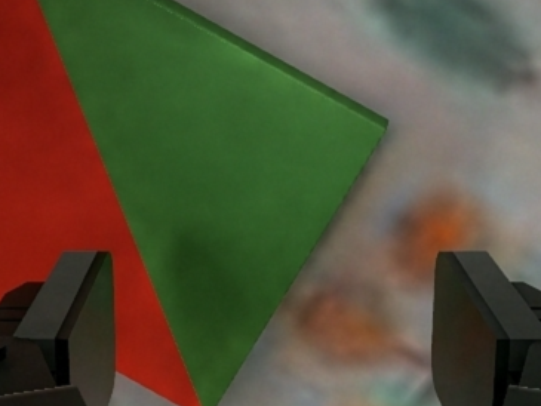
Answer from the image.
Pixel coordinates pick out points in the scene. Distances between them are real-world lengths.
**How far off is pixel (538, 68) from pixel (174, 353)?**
84 mm or so.

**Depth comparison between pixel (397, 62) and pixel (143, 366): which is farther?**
The farther one is pixel (143, 366).

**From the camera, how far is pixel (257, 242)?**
The camera is 187 mm from pixel (257, 242).

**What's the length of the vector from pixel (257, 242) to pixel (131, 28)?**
Roughly 43 mm.

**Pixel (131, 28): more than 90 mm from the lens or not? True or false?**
true

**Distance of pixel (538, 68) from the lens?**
Somewhere near 168 mm.

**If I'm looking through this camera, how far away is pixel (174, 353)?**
201 mm from the camera.

